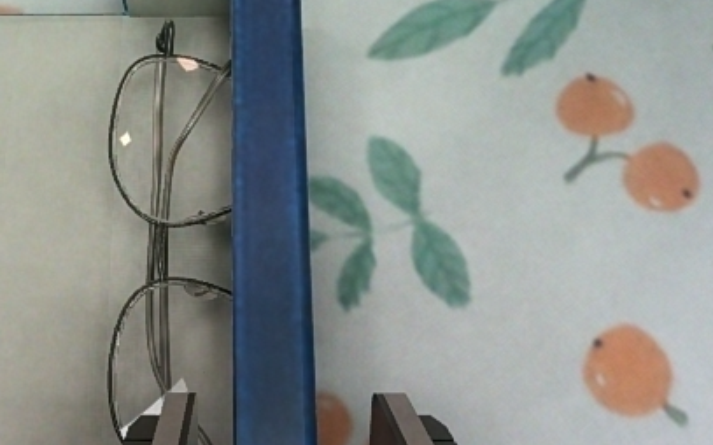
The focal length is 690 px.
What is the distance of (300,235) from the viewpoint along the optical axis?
169 millimetres

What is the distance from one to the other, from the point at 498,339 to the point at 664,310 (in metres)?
0.049

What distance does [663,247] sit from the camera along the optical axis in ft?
0.728

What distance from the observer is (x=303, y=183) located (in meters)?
0.174

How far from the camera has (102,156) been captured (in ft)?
0.658

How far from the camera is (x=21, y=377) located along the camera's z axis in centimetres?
17.7

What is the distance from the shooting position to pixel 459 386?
0.198 m

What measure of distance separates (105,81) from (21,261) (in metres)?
0.062

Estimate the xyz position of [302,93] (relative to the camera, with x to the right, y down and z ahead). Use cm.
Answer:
(-1.5, -3.4, 18.2)

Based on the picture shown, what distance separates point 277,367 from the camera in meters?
0.157

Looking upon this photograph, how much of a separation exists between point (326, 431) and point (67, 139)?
11.5cm

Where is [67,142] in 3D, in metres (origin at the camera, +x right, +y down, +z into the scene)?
(-0.088, -0.024, 0.200)

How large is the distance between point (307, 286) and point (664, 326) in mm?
110

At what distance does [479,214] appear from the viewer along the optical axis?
216 millimetres

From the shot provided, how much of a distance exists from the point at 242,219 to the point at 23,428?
0.083 metres

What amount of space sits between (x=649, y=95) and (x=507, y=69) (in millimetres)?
45

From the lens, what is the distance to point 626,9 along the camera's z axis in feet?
0.817

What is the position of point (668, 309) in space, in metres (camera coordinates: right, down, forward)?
(0.087, 0.025, 0.216)
